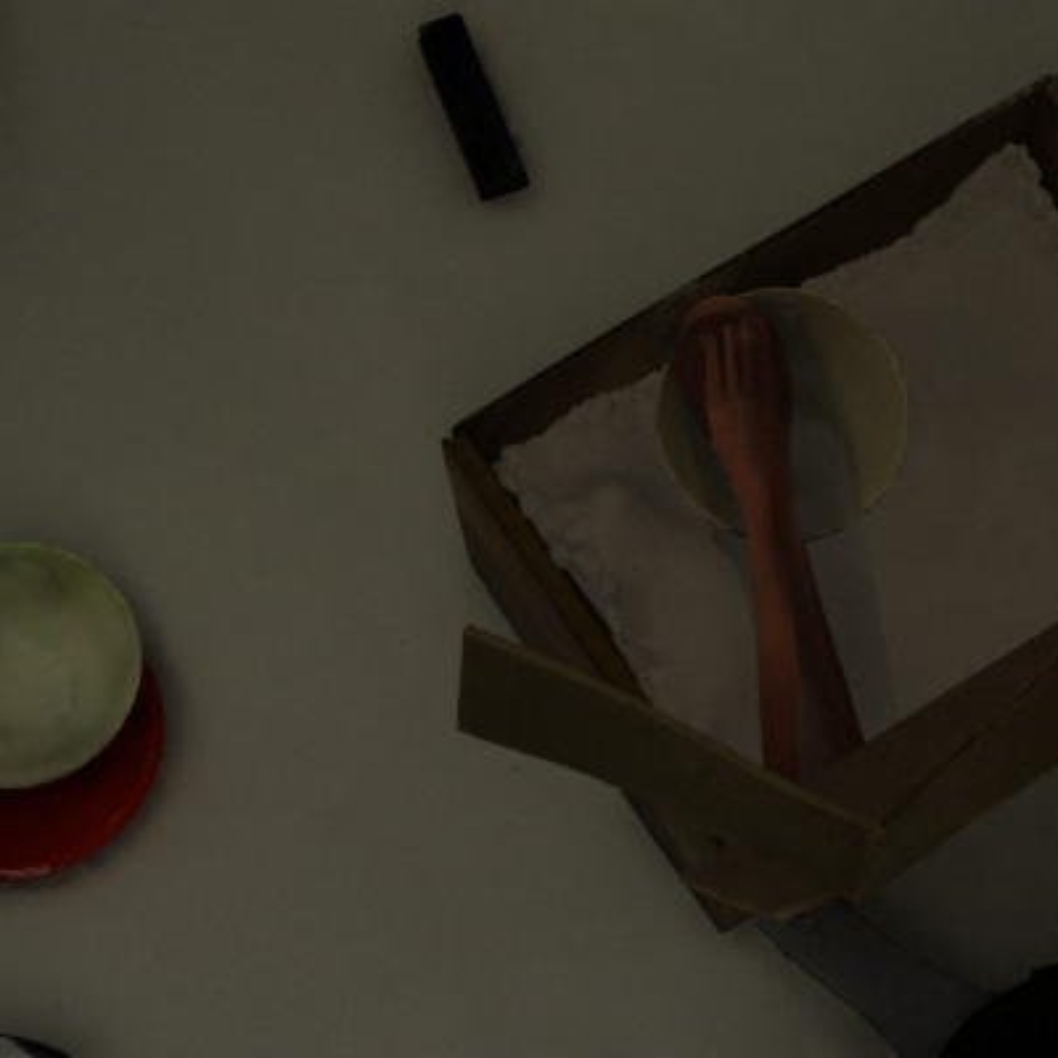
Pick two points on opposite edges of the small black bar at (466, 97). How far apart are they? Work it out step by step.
Physical size ≈ 7.0 cm
Opposite edges: (435, 21), (506, 195)
Size in the image = sqrt((506 - 435)^2 + (195 - 21)^2) = 188 px
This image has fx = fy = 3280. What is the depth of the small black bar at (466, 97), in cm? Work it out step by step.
Distance from the camera = focal length * physical size / size in the image = 3280 * 7.0 / 188 = 122.1 cm
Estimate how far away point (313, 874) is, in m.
1.073
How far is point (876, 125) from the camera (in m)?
1.194
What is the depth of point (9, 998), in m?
1.053
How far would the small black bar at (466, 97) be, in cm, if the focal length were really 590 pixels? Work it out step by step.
Distance from the camera = focal length * physical size / size in the image = 590 * 7.0 / 188 = 22.0 cm
